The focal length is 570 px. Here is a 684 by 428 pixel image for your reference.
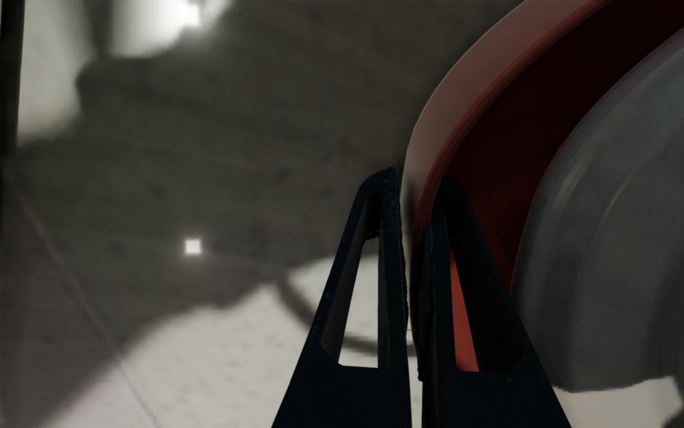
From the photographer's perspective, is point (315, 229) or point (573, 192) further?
point (315, 229)

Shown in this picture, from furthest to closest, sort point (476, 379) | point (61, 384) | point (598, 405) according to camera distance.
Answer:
point (61, 384) → point (598, 405) → point (476, 379)

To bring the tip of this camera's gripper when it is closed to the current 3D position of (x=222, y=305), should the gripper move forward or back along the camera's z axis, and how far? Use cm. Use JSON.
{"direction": "forward", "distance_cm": 3.8}

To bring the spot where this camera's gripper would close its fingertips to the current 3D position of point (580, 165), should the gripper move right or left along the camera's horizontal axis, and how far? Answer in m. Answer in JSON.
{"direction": "right", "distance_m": 0.025}

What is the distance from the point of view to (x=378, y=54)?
13.4 centimetres

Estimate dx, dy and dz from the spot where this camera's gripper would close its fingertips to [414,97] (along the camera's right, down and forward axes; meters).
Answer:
(0.003, -0.023, 0.016)

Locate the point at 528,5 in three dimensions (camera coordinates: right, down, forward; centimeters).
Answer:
(3.5, -3.9, 10.8)

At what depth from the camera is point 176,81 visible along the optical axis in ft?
0.424

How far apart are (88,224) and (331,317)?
8.4 centimetres

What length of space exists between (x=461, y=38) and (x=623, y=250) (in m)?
0.063

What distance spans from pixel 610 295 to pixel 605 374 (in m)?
0.021

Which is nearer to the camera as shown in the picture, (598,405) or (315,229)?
(598,405)

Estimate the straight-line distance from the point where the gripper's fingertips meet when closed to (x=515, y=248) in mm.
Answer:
45

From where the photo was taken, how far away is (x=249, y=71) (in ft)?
0.430

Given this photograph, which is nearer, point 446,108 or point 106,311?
point 446,108

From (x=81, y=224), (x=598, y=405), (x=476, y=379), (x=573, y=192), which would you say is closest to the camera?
(x=476, y=379)

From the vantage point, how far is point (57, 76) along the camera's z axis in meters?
0.124

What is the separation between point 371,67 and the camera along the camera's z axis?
13.6cm

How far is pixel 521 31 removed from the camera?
10.0cm

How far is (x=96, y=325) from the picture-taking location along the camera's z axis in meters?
0.158

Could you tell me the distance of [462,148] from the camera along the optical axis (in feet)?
0.447

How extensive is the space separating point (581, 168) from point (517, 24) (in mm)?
29

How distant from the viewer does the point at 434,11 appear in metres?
0.132

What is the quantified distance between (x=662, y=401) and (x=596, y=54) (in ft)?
0.252

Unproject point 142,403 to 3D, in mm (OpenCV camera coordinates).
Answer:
(-61, 58, 175)

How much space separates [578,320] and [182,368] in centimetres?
11.5

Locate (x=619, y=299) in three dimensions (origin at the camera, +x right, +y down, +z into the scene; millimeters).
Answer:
(51, 16, 105)
